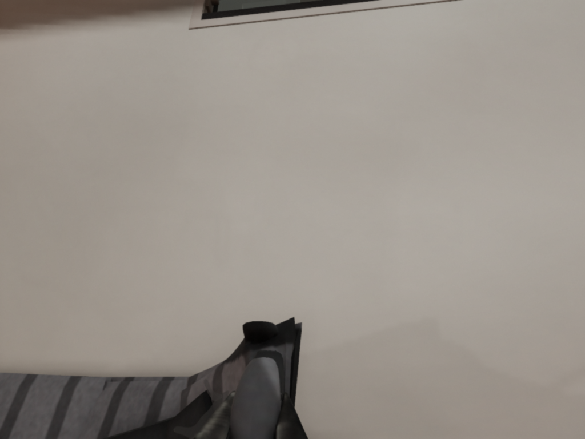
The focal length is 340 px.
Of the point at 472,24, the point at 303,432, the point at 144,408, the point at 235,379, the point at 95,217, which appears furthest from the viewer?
the point at 472,24

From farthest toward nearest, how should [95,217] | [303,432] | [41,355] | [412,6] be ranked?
[412,6]
[95,217]
[41,355]
[303,432]

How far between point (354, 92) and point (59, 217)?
0.251 metres

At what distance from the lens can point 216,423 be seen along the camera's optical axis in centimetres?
8.5

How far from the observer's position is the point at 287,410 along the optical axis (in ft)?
0.298

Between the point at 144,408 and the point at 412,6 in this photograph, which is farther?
the point at 412,6

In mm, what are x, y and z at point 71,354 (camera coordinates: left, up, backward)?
(128, -78, -195)

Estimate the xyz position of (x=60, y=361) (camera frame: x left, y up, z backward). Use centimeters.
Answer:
(13.3, -8.2, -19.4)

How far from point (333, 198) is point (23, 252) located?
219 mm

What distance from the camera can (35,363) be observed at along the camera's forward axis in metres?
0.195

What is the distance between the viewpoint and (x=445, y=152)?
245 mm

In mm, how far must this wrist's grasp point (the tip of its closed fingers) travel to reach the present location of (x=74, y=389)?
134

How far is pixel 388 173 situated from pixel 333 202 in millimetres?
46

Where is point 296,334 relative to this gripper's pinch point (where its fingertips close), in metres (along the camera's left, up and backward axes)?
(-0.011, 0.014, -0.022)

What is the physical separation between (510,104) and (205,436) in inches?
11.80

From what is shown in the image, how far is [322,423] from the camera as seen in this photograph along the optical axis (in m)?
0.167

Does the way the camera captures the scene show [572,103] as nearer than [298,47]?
Yes

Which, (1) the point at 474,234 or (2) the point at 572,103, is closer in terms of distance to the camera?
(1) the point at 474,234

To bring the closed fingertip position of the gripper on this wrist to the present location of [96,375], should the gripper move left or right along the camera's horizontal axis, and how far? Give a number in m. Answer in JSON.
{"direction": "left", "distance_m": 0.100}

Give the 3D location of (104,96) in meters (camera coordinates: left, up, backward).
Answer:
(0.175, 0.115, -0.314)

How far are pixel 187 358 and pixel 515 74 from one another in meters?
0.327

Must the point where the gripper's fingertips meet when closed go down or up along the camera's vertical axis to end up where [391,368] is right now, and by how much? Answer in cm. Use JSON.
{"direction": "down", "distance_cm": 2.3}

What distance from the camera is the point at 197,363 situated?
18.6cm

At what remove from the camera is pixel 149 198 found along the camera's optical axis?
0.248 m

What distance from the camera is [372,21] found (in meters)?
0.336

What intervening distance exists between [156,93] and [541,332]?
1.108 feet

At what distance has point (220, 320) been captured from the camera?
0.648 feet
